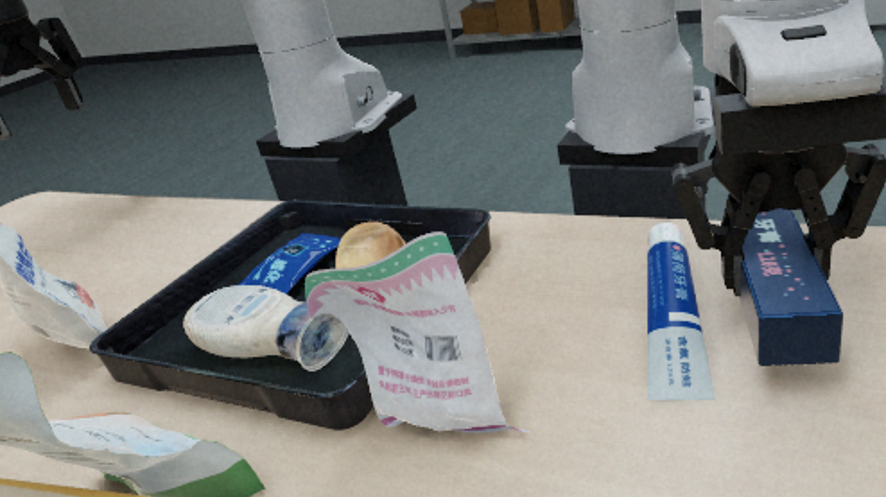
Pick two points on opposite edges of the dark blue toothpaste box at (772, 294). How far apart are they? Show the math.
Real size ≈ 5.9 cm
Opposite edges: (741, 304), (826, 279)
Apparent size = √((826 - 741)² + (304 - 279)²) = 89 px
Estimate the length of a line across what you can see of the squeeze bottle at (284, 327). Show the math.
Real size ≈ 14.4 cm
Opposite edges: (188, 312), (346, 338)
Apparent size = √((346 - 188)² + (338 - 312)²) = 160 px
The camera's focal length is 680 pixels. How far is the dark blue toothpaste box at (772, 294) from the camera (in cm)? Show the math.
Distance from the camera = focal length × real size / apparent size = 680 × 5.9 / 89 = 45.1 cm
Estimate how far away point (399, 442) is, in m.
0.475
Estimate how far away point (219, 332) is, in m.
0.563
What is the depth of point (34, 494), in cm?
38.1
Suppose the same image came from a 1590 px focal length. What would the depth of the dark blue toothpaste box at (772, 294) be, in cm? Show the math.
Distance from the camera = focal length × real size / apparent size = 1590 × 5.9 / 89 = 105.4 cm
